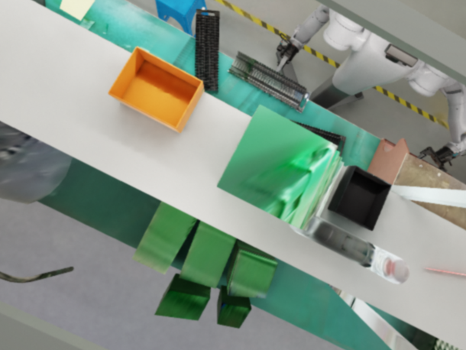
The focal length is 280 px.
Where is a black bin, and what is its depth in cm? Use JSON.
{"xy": [368, 202], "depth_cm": 105.9}
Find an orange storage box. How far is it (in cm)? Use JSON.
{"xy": [163, 104], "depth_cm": 100.0}
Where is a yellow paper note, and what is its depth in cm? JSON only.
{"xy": [76, 1], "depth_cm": 146.7}
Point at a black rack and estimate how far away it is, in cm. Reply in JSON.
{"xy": [205, 40], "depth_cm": 150.4}
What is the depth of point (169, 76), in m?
1.012
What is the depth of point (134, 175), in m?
0.971
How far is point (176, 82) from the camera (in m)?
1.013
